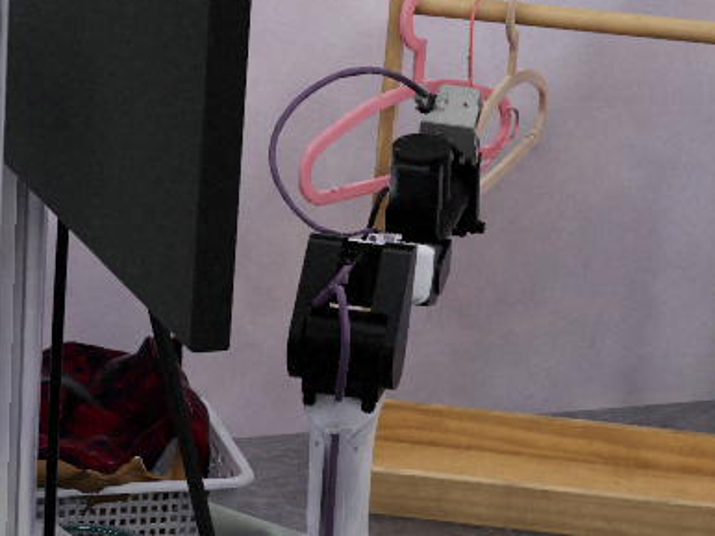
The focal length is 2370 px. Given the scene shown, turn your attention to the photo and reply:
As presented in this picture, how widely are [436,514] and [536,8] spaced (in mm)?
572

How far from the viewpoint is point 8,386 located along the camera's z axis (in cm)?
158.0

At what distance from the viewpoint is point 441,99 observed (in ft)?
7.632

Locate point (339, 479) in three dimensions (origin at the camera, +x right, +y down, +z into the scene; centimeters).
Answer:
(-1.5, 17.8, 201.1)

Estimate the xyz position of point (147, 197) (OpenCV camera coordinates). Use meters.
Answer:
(-0.110, -0.037, 1.245)

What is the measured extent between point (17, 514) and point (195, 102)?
1.754 ft

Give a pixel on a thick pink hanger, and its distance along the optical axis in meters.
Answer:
[338,197], 2.544 meters

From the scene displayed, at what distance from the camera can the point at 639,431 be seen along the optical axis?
2825mm

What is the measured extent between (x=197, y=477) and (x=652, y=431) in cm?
135.0

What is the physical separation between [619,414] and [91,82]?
1.788m

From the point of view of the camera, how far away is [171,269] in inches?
47.80

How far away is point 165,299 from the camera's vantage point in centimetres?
122.4

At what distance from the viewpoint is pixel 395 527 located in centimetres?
262.8

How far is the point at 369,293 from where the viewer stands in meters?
2.026

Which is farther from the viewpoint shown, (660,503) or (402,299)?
(660,503)

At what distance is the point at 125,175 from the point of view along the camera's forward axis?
50.34 inches
